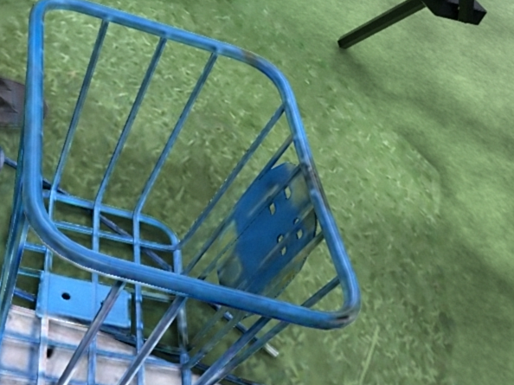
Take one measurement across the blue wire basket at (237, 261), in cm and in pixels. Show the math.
Actual span ≈ 19.0 cm
Edges: (11, 210), (346, 252)
Apparent span = √((346 − 11)² + (252 − 210)²) = 338 px
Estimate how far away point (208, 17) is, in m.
1.043
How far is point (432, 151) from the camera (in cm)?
101.6
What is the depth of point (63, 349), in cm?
55.3
